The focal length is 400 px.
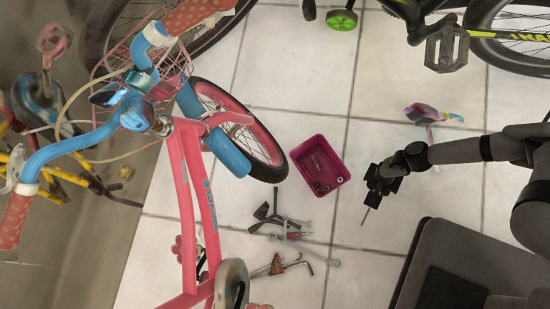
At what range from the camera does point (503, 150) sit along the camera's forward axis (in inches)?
34.63

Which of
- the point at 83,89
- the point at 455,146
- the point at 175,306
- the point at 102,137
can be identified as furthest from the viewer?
the point at 455,146

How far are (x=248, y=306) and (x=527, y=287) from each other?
698mm

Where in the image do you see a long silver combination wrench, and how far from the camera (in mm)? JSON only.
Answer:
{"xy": [304, 249], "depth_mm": 1284}

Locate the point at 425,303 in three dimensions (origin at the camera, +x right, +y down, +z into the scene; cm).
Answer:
(38.4, 38.0, 101.5)

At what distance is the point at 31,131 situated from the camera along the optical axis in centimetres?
72.7

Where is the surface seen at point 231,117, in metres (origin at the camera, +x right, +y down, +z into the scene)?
(-0.110, -0.094, 1.017)

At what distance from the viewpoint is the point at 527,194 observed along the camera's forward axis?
26.06 inches

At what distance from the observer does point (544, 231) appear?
608mm

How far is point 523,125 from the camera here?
845 millimetres

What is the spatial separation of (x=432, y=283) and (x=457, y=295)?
0.204ft

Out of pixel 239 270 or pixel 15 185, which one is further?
pixel 239 270

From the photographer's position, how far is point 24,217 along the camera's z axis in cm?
69.4

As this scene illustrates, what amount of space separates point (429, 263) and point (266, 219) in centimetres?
50.7

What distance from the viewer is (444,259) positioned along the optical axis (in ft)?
3.433

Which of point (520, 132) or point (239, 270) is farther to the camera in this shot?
point (239, 270)

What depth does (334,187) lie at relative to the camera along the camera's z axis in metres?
1.274

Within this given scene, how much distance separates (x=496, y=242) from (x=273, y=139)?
0.726 meters

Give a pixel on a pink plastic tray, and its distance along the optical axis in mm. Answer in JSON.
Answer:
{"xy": [319, 161], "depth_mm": 1368}

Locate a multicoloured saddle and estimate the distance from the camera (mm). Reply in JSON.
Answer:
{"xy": [425, 117], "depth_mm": 1273}
